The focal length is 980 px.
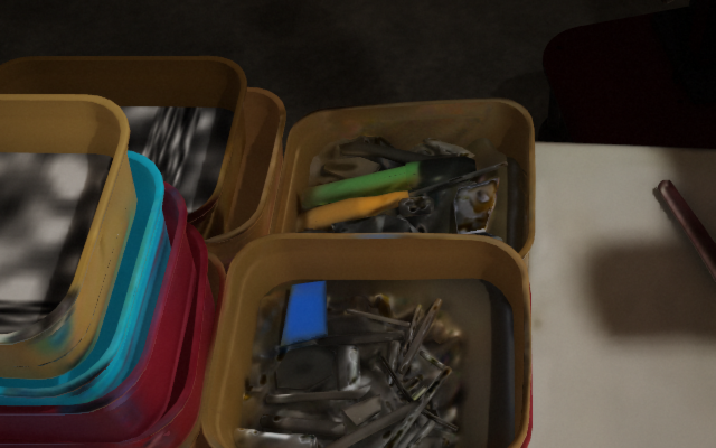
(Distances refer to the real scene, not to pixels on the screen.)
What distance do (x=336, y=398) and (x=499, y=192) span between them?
225 mm

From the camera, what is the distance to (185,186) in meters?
0.719

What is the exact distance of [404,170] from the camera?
2.531ft

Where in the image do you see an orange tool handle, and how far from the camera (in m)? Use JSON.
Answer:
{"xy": [332, 213], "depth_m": 0.775}

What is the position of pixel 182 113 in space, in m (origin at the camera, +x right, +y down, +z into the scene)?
(-0.136, -0.086, 0.764)

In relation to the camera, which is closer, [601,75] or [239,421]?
[239,421]

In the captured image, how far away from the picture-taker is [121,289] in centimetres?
59.1

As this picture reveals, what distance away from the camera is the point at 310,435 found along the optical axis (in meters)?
0.622

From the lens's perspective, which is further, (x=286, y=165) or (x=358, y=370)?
(x=286, y=165)

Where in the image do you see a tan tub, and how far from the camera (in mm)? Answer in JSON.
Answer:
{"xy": [58, 329], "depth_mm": 471}

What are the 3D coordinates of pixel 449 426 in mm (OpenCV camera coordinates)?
(57, 126, 614)

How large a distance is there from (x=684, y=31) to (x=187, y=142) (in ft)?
3.310

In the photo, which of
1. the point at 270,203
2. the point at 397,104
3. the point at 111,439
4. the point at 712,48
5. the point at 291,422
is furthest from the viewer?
the point at 712,48

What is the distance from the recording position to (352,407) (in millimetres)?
633

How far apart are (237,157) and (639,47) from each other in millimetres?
970

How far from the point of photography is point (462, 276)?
0.671 meters

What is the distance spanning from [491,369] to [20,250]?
11.69 inches

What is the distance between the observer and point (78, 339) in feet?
1.615

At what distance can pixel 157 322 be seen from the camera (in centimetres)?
52.7
